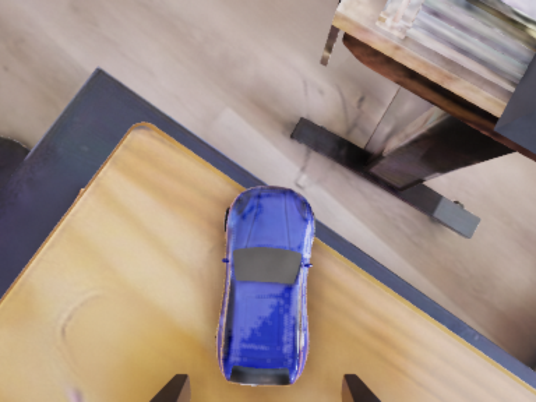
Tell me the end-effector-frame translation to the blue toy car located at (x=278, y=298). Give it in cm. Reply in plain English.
The TCP reaches the blue toy car located at (x=278, y=298) after a tool-frame translation of 0.4 cm to the right, 2.5 cm up and 1.0 cm forward.

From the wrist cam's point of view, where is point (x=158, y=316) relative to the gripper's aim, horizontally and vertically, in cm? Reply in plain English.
Getting the TCP in line with point (x=158, y=316) takes 4.2 cm to the left and 0.4 cm up.

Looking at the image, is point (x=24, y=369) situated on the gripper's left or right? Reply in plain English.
Point (x=24, y=369) is positioned to the gripper's left.

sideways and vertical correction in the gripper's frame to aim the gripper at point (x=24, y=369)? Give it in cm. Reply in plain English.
Aligning the claw with point (x=24, y=369) in the tool frame takes 9.2 cm to the left and 1.2 cm down.

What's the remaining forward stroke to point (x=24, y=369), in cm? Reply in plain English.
The axial distance from the jaws to point (x=24, y=369) is 1.5 cm.

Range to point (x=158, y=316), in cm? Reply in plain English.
Point (x=158, y=316) appears at a camera distance of 13.0 cm.

